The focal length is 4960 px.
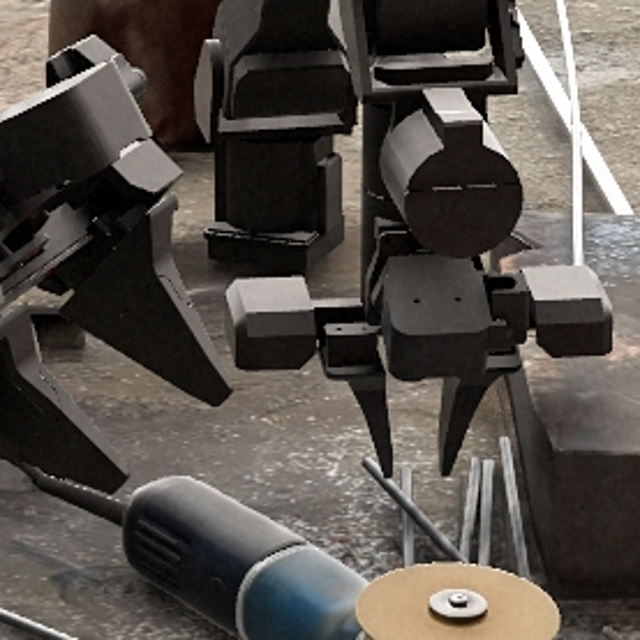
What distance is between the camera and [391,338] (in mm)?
2363

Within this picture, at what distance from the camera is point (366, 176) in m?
2.403

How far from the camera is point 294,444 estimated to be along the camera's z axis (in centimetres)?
257.5

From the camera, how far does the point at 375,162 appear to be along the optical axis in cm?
239.2

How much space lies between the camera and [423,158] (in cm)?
230.5

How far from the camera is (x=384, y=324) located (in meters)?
2.384

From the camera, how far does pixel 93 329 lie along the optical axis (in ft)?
6.111

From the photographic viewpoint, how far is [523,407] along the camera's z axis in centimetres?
252.1

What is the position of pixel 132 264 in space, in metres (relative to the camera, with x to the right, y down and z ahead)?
(-0.070, -0.021, 1.847)

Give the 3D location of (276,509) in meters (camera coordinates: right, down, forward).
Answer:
(-0.022, 0.096, 2.500)

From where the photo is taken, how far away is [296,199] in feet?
9.266

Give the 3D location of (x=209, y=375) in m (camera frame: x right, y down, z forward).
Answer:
(-0.041, 0.021, 1.843)
